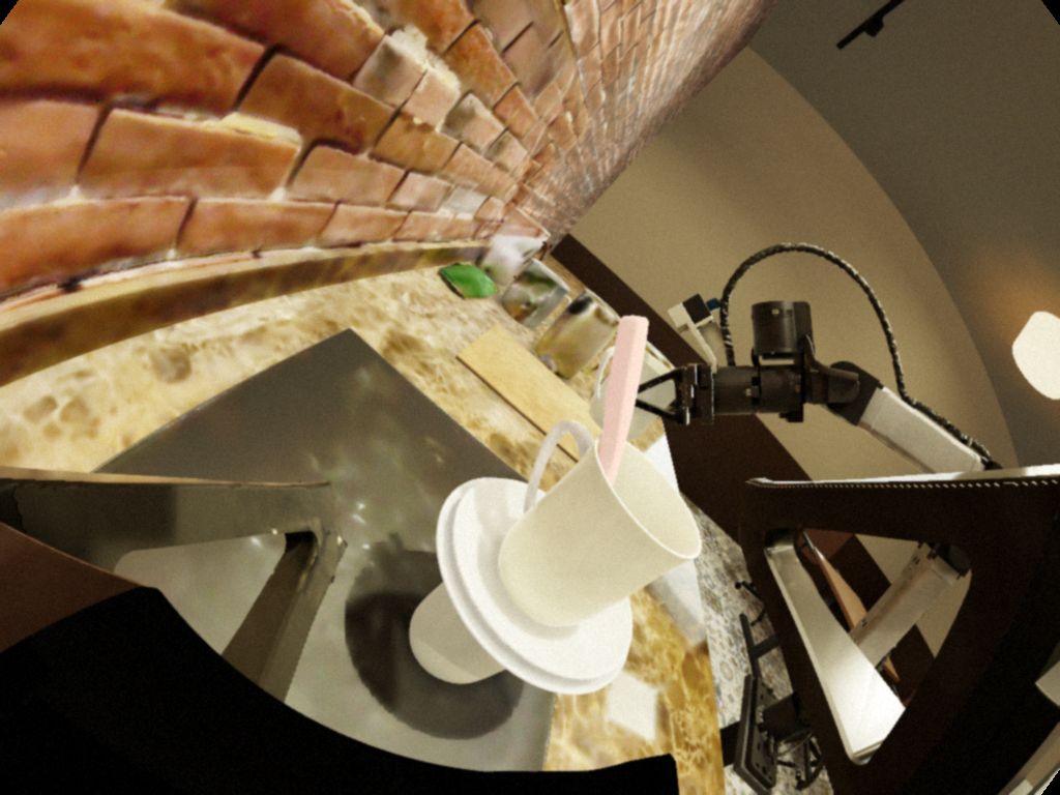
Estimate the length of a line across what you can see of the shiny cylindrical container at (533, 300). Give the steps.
True size ≈ 16.0 cm
Endpoints: (515, 321), (556, 274)
Size in pixels = √((556 - 515)² + (321 - 274)²) = 62 px
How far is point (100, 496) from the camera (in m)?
0.029
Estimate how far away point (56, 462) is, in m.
0.175
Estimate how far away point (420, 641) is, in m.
0.273
